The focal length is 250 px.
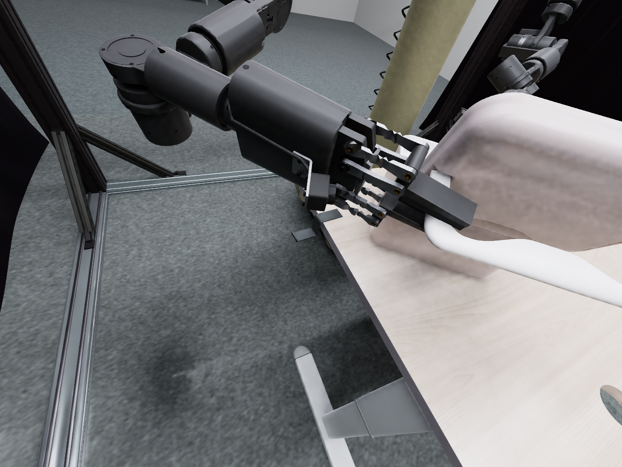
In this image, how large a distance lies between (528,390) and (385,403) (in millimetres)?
188

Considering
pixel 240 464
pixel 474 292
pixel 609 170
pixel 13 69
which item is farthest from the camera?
pixel 13 69

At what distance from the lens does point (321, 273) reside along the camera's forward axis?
1.108 m

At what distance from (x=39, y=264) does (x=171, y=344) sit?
0.588m

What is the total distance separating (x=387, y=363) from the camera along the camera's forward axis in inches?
35.89

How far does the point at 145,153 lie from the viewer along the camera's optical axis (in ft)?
4.605

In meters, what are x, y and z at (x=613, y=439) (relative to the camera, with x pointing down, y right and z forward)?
(0.241, 0.355, 0.291)

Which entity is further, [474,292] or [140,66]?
[474,292]

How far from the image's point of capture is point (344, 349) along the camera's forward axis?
0.916 metres

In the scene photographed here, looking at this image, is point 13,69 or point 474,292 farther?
point 13,69

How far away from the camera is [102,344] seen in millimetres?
794

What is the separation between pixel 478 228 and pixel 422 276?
108 millimetres

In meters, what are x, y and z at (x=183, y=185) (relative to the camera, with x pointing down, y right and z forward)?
(-0.241, -0.642, 1.282)

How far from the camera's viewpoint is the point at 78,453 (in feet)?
2.058

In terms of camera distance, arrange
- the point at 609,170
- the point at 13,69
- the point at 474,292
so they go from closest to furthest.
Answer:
the point at 609,170 < the point at 474,292 < the point at 13,69

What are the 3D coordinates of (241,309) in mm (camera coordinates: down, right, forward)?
(283, -257, 942)

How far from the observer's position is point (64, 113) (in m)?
0.907

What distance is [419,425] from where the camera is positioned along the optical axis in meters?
0.328

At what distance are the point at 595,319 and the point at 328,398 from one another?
0.671 meters

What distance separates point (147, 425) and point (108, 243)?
686 millimetres

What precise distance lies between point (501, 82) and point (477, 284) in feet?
1.677

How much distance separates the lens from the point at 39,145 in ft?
4.097
